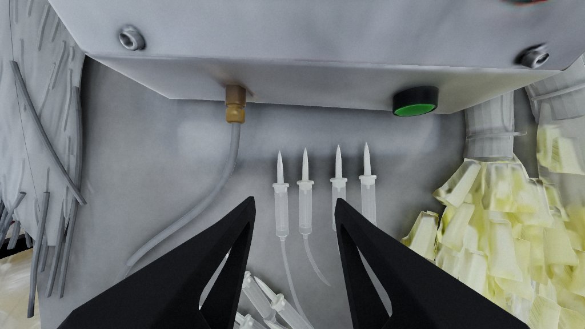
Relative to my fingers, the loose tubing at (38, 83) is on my left.
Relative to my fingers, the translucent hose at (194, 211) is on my left.
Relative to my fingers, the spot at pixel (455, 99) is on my right.
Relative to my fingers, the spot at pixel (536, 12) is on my right.
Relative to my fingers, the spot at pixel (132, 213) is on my left.
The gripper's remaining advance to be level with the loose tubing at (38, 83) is 3 in.
